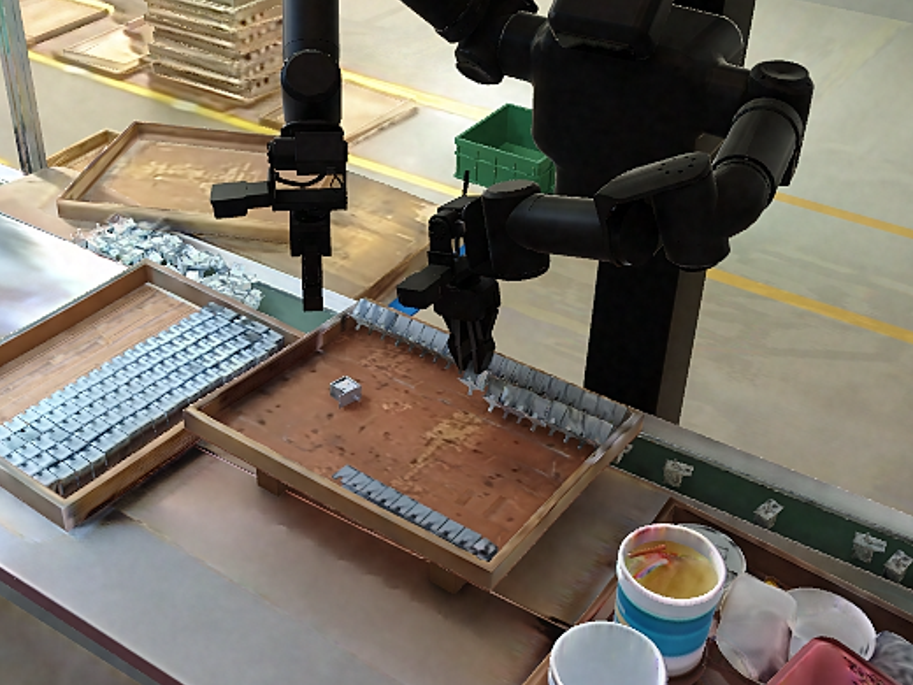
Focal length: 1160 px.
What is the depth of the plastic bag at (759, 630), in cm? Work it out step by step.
True span ~ 9.3 cm
Edge pixels: (719, 612), (789, 645)
Span in pixels = sqrt((789 - 719)**2 + (645 - 612)**2) = 77 px
Distance = focal length * true span / span in pixels = 1160 * 9.3 / 77 = 140.1 cm
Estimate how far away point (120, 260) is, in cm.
213.4
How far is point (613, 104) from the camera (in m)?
1.63
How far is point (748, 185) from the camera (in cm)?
135.3
